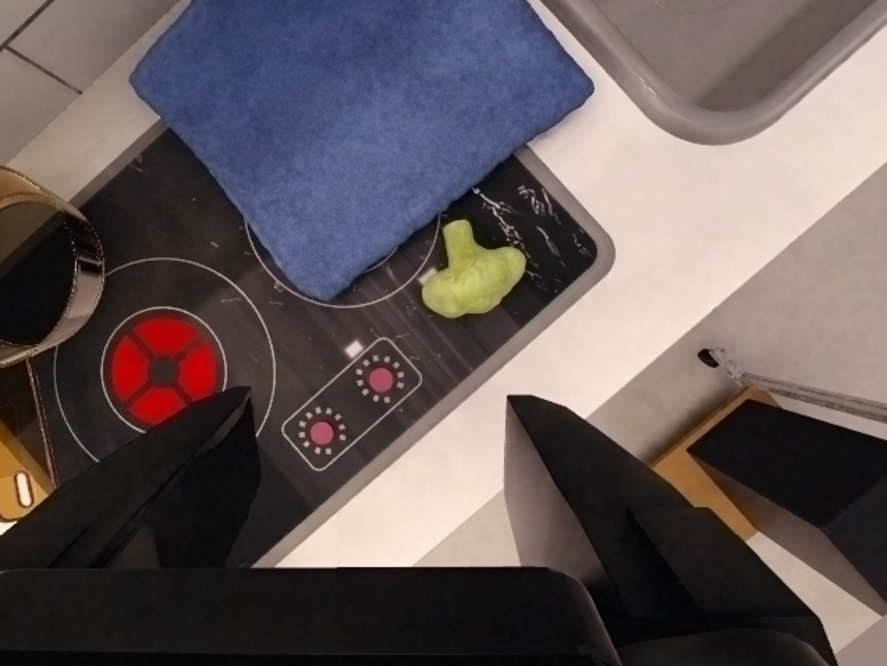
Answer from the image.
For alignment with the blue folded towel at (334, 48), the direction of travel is left.
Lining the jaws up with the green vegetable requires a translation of 3 centimeters right and 2 centimeters up.
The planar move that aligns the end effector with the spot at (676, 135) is 13 centimeters right and 8 centimeters up.
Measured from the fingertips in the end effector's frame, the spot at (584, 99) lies 8 centimeters right, 9 centimeters up and 10 centimeters forward.
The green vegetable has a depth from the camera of 15 centimeters.
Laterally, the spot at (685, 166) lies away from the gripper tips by 13 centimeters right.
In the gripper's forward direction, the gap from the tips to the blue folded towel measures 11 centimeters.
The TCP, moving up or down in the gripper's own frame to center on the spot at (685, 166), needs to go 7 centimeters up.
